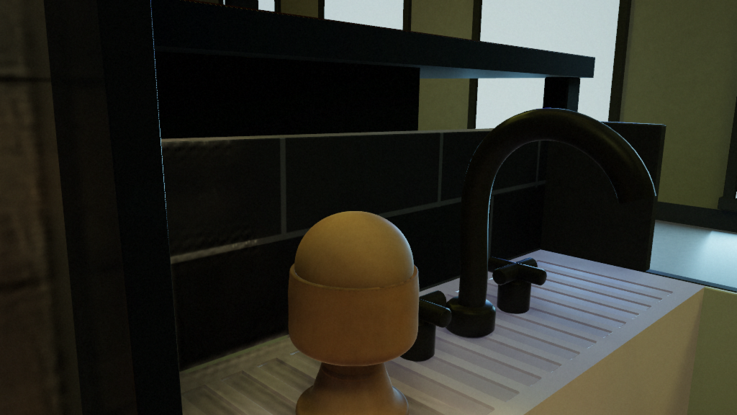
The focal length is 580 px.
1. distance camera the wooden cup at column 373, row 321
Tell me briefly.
7.4 in, roughly.
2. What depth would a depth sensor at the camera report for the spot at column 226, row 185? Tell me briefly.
About 9.7 in from the camera.
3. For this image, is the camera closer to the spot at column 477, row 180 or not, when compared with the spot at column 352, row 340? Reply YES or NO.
NO.
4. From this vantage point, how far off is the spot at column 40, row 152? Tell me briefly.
It's about 6.5 in away.
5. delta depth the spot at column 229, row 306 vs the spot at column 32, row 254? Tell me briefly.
About 3.5 in.
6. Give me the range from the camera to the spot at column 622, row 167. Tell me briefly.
8.9 in, roughly.
